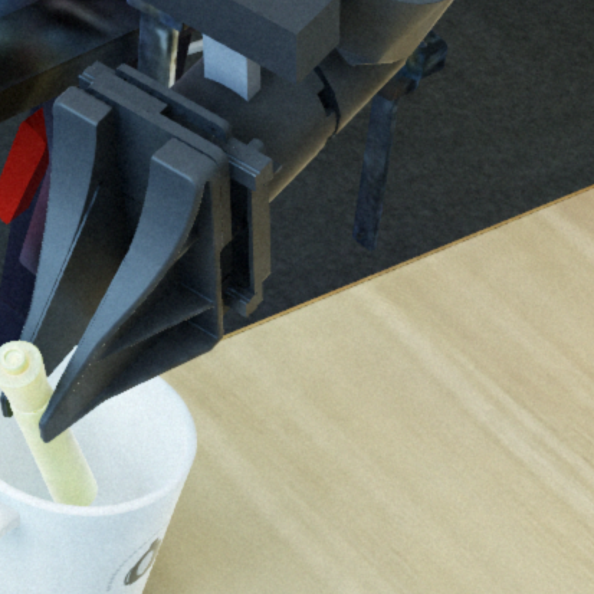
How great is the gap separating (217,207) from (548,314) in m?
0.381

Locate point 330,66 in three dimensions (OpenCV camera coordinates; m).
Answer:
(0.012, -0.087, 0.903)

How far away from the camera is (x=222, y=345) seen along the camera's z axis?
1130mm

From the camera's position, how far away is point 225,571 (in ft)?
3.336

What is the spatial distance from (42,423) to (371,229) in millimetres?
532

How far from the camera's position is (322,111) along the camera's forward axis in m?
0.902

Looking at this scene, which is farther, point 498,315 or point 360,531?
point 498,315

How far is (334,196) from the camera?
8.186ft

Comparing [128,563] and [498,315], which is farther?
[498,315]

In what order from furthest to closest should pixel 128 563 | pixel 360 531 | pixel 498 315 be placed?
pixel 498 315, pixel 360 531, pixel 128 563

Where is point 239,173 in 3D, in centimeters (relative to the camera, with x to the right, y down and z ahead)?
(-2.0, -4.4, 84.4)

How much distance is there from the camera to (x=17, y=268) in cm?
137.0

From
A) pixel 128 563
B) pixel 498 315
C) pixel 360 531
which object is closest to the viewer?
pixel 128 563

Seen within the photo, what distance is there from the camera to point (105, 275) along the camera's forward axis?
2.971 ft

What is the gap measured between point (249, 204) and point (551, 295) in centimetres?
37.6

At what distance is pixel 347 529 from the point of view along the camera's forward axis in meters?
1.050

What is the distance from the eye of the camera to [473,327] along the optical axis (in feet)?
3.864

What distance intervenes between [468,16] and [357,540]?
183.6 centimetres

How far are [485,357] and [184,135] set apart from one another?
0.357 m

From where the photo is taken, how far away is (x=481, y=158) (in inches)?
102.34

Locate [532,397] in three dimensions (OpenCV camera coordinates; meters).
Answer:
(0.113, 0.048, 1.145)

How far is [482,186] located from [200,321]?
167.4 centimetres
